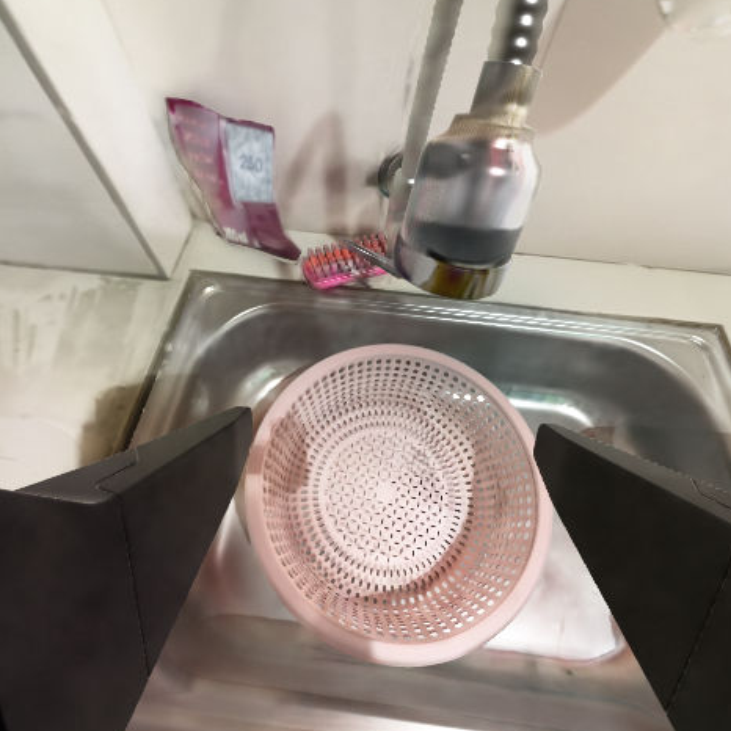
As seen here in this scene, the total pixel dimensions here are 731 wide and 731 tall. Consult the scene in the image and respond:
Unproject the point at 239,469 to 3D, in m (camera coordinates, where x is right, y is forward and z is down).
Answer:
(-0.032, 0.096, 0.026)

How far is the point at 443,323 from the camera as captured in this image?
0.424 meters

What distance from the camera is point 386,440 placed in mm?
476

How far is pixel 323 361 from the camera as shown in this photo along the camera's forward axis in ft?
1.333

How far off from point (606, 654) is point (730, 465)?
8.65 inches

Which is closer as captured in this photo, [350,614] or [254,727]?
[254,727]

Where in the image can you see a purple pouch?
(248,217)

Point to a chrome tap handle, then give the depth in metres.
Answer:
(374, 259), 0.297 metres

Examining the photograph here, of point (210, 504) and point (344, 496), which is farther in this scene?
point (344, 496)

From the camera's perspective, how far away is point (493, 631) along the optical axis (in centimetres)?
30.9

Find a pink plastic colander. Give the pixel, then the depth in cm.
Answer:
[298,603], 30.9 cm

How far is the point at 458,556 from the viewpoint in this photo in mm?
420

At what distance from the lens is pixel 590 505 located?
0.085 meters

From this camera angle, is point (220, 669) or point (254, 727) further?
point (220, 669)

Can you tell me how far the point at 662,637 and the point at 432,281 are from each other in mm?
114

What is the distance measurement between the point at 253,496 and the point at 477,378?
24.9 cm

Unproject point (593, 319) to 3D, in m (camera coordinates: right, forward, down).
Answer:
(0.248, 0.427, -0.051)

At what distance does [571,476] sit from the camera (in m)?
0.091

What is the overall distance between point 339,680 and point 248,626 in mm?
117

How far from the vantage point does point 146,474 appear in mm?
61
